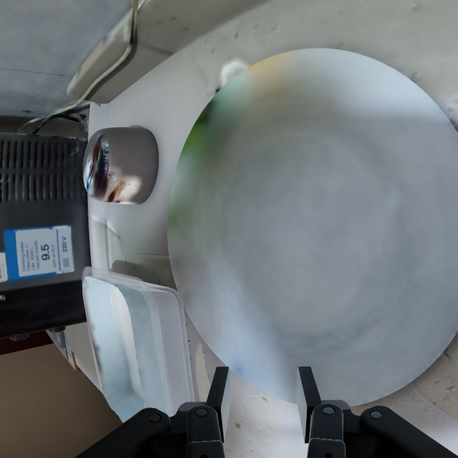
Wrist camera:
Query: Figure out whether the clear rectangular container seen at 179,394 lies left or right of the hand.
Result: Left.
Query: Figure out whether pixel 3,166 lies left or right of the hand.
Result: Left.
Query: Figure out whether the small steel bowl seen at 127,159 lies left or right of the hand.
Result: Left.
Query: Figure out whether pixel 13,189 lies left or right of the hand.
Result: Left.
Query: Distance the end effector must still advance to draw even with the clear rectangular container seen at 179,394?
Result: Around 12.7cm.
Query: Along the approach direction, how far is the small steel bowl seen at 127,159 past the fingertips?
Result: Around 15.6cm.
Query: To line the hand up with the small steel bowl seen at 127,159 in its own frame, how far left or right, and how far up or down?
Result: 14.0cm to the left / 14.3cm up.
